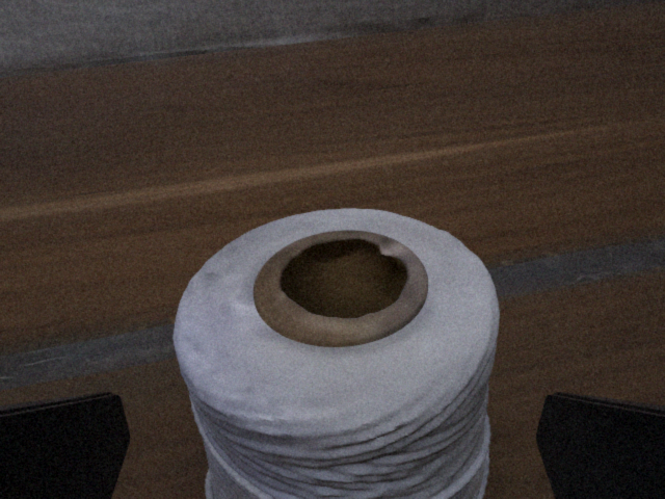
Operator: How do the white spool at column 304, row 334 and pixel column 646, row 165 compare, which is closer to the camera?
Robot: The white spool at column 304, row 334
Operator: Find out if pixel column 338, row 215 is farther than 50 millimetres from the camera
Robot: Yes
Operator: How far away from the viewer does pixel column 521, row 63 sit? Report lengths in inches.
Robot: 15.9 inches
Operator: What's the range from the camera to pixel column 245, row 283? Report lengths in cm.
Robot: 9.8 centimetres
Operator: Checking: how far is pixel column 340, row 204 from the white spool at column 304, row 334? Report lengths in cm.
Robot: 20.6 centimetres
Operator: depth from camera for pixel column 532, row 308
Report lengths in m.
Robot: 0.233 metres
